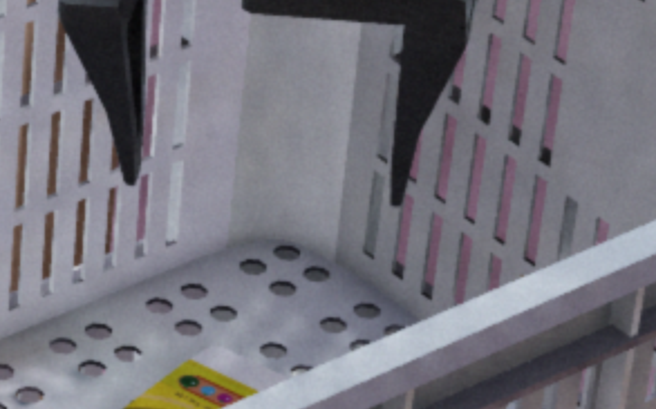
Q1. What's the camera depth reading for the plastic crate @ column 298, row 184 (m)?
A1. 2.19 metres

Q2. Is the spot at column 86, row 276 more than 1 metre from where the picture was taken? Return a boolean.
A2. true

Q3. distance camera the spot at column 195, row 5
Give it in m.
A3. 2.11 metres

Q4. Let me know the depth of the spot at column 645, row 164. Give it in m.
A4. 2.03 metres

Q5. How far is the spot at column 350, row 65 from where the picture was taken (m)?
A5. 2.15 metres

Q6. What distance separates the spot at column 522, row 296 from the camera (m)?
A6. 1.64 metres

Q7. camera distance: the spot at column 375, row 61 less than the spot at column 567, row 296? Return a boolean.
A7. false

